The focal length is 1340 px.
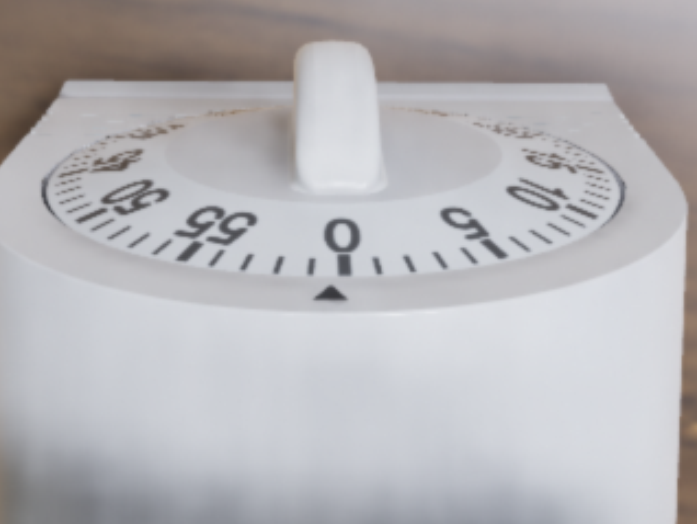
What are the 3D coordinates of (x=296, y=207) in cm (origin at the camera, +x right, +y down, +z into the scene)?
(-0.5, -0.5, 13.1)

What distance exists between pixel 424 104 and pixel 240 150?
0.045m

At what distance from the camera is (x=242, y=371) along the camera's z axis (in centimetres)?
11.5

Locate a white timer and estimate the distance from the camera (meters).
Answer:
[351,402], 0.115 meters

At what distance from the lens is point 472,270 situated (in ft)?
0.404

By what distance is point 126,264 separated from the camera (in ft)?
0.407

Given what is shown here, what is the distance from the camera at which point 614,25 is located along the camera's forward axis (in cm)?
19.5

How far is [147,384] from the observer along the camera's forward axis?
11.8 cm

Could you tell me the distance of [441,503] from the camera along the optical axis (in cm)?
11.7

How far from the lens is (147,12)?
7.65 inches

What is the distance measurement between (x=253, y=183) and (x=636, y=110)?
0.081 m

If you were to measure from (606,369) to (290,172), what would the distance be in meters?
0.038

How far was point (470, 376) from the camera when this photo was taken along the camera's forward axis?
0.116 metres

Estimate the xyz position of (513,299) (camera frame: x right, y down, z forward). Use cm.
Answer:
(1.4, 0.3, 11.7)
